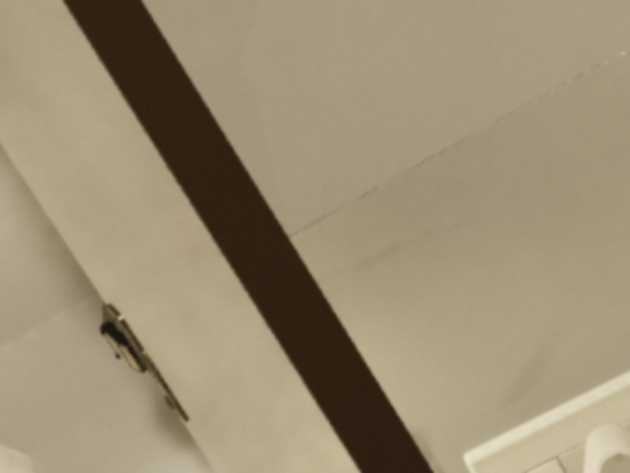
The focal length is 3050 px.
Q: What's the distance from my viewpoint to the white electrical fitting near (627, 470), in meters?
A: The camera is 1.67 meters from the white electrical fitting near (627, 470).
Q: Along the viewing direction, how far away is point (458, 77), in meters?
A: Close to 1.61 meters.
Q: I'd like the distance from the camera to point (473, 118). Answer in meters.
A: Point (473, 118) sits about 1.62 meters away.
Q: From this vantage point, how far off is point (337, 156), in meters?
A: The depth is 1.62 meters.
